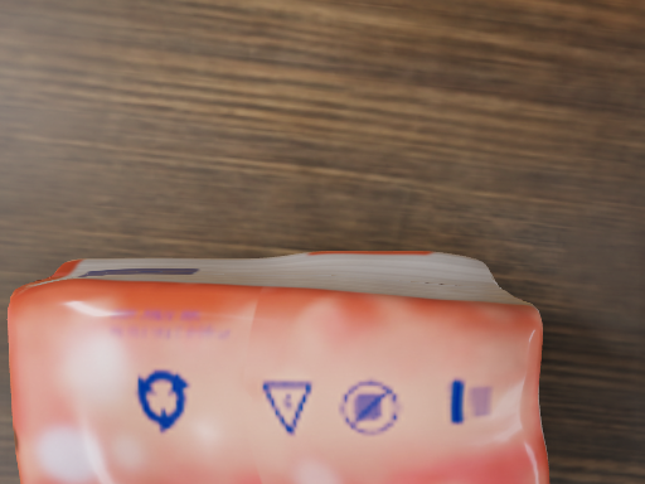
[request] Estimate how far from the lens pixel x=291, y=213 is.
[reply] 5.2 inches
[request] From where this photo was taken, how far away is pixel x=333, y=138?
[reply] 5.1 inches
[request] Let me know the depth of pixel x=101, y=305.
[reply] 2.8 inches
